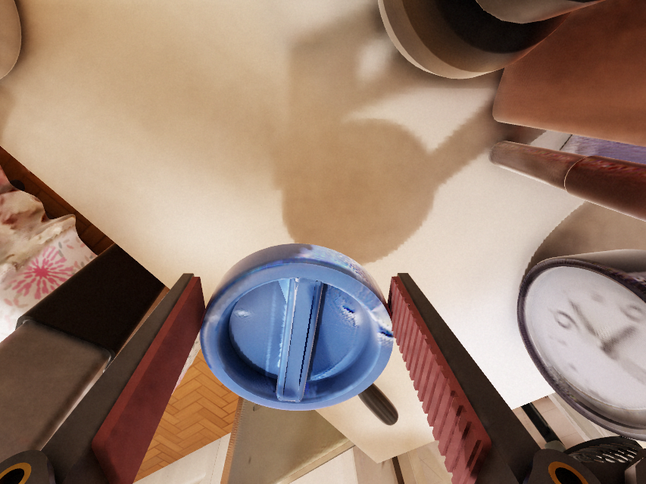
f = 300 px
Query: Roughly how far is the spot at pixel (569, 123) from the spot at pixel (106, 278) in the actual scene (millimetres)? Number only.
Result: 717
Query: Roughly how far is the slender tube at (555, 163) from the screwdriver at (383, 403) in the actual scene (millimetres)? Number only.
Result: 214
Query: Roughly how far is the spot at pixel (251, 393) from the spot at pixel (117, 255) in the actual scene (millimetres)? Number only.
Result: 665
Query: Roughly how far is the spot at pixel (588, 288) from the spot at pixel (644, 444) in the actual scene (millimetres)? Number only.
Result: 398
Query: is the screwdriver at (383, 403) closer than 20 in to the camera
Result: Yes
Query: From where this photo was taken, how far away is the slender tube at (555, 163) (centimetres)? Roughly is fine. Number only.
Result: 14
